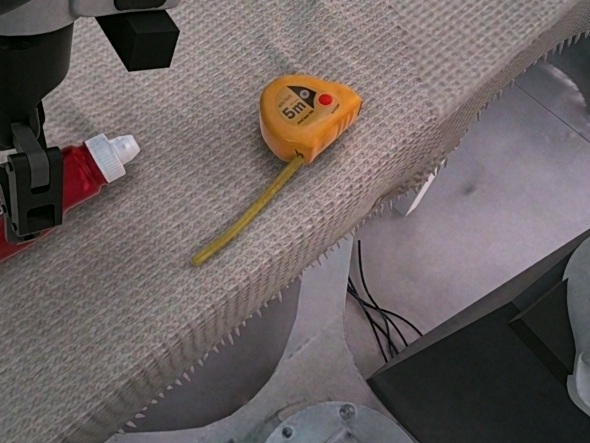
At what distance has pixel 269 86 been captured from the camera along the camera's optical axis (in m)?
0.40

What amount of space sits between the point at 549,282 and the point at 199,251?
0.26m

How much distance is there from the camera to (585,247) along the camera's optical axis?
0.37 m

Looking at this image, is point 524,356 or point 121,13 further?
point 524,356

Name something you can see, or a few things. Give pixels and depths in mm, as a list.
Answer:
- yellow tape measure (311, 126): 387 mm

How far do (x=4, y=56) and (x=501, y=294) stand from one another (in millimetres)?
473

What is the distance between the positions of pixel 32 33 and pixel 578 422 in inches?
17.76

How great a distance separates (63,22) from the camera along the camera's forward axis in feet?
0.72

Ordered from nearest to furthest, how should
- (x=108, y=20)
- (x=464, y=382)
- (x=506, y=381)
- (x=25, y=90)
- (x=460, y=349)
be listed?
(x=25, y=90)
(x=108, y=20)
(x=506, y=381)
(x=460, y=349)
(x=464, y=382)

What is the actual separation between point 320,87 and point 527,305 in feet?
0.75

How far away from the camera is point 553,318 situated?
355 millimetres

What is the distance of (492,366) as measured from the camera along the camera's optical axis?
1.556 ft

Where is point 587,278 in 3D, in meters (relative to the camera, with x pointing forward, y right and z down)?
(0.349, 0.196, 0.038)

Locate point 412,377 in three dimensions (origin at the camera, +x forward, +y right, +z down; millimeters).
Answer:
(715, 162, 216)

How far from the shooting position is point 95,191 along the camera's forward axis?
0.38 meters

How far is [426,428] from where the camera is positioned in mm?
811

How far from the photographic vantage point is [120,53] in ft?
0.86

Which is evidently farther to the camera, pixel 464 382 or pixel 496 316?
pixel 464 382
